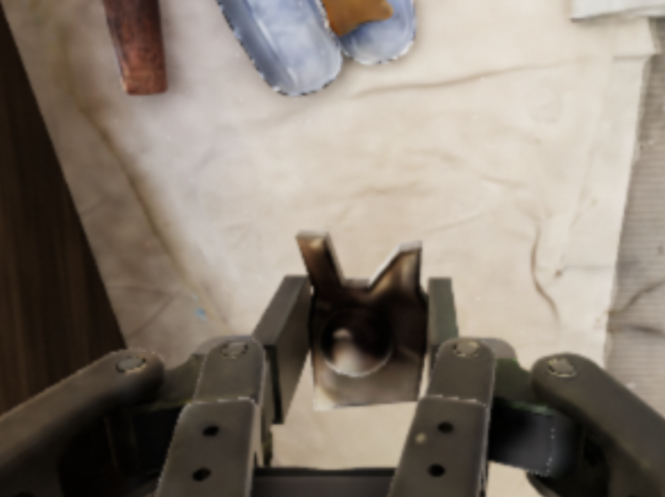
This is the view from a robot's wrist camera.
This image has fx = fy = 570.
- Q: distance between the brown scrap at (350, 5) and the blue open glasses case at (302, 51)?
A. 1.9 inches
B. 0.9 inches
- A
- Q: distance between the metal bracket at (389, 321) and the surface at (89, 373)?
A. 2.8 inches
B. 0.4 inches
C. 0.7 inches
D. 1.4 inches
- A
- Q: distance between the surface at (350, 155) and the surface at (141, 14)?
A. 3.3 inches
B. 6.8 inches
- B
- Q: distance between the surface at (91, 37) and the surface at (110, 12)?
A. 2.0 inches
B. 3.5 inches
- A
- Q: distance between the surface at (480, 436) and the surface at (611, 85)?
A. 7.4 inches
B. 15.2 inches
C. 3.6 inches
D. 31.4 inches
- B
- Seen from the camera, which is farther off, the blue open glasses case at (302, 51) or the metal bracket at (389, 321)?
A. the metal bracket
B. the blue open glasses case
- B
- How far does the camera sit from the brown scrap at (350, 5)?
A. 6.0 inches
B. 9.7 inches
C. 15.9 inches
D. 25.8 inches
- C
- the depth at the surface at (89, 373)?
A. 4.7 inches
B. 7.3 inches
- A
